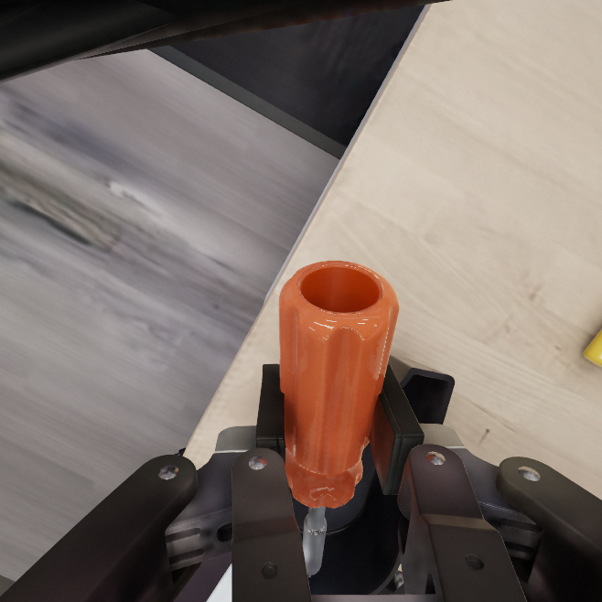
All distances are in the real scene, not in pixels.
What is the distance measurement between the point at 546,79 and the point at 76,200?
1.127m

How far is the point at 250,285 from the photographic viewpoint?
1.152 m

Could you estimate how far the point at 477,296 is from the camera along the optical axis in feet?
0.989

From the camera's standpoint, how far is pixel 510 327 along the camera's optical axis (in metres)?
0.307

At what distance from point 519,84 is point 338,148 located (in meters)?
0.857

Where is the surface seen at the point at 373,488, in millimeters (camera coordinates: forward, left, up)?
(318, -55, -142)

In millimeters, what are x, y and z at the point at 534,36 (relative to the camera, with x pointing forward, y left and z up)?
(272, -150, 170)

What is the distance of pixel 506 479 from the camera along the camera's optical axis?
8.9 cm

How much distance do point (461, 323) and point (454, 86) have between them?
160 mm

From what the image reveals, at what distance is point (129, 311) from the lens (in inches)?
45.31

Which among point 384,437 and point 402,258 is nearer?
point 384,437

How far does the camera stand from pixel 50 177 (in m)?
1.077

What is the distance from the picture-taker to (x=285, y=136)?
1086mm

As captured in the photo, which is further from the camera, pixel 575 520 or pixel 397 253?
pixel 397 253

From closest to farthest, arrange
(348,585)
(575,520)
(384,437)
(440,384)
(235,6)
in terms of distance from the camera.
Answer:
(235,6) < (575,520) < (384,437) < (440,384) < (348,585)

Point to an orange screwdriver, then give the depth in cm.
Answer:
[321,429], 11.3 cm

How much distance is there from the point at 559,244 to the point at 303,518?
0.906ft

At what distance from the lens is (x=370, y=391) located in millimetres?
106
